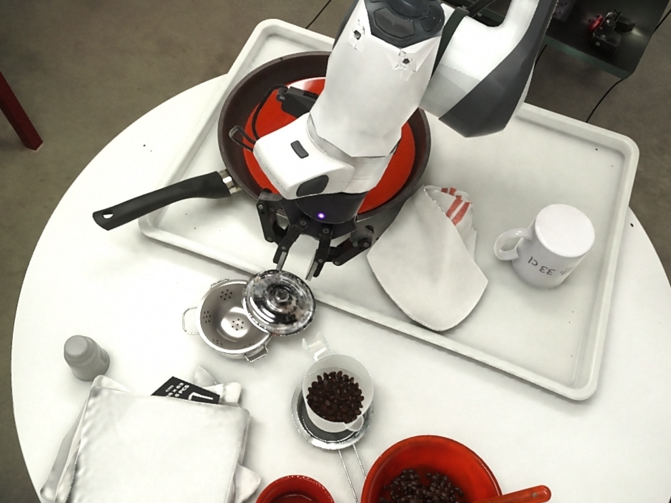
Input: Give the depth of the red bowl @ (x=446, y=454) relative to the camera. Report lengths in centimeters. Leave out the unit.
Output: 77.8
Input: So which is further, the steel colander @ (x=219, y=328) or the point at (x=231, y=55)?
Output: point at (x=231, y=55)
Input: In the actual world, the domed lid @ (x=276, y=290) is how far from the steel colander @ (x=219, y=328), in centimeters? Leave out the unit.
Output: 9.2
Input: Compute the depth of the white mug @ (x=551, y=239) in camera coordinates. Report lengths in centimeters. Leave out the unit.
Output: 84.8
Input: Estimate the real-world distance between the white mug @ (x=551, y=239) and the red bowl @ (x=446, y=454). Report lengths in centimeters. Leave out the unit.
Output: 30.4
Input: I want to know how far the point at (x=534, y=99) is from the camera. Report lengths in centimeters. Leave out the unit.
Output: 204.0
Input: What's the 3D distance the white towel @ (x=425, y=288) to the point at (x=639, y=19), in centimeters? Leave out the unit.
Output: 61.4
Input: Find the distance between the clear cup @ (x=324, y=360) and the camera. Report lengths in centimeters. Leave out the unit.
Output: 78.2
